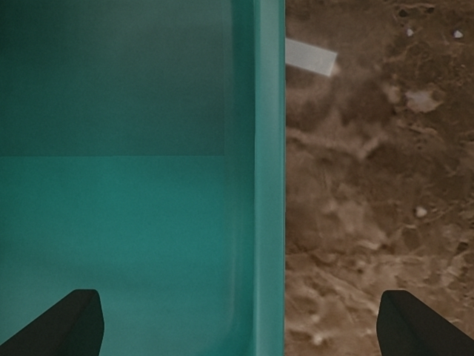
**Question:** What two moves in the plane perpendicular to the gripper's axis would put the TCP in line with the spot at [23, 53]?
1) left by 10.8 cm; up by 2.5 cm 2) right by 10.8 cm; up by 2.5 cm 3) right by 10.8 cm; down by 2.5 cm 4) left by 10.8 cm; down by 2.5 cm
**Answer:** 1) left by 10.8 cm; up by 2.5 cm

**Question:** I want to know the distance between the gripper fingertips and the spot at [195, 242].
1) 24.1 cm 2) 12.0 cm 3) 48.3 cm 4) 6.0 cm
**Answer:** 2) 12.0 cm

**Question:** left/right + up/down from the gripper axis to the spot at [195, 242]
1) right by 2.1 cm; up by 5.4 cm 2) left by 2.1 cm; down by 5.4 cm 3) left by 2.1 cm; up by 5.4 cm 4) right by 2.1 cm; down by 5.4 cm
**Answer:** 2) left by 2.1 cm; down by 5.4 cm

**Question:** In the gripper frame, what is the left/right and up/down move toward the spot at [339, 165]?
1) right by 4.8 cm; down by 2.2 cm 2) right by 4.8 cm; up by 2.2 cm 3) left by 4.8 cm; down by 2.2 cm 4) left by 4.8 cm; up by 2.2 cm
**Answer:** 1) right by 4.8 cm; down by 2.2 cm

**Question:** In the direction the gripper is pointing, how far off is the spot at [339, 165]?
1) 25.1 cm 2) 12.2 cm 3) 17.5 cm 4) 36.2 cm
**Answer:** 2) 12.2 cm

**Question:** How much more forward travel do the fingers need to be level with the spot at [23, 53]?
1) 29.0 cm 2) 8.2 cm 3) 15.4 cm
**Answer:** 3) 15.4 cm

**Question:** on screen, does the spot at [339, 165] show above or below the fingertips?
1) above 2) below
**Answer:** 1) above

